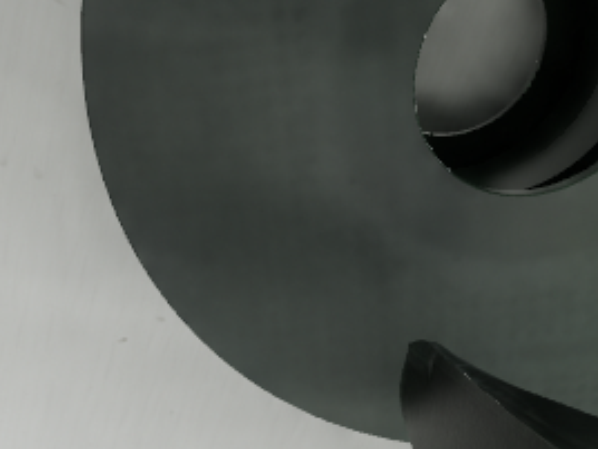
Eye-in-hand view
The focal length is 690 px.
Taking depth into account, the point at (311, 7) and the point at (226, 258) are 6.0 cm apart.
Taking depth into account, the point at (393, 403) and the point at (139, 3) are 11.8 cm apart.
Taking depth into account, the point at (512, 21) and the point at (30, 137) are 15.4 cm apart.
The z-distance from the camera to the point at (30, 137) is 21.9 cm.
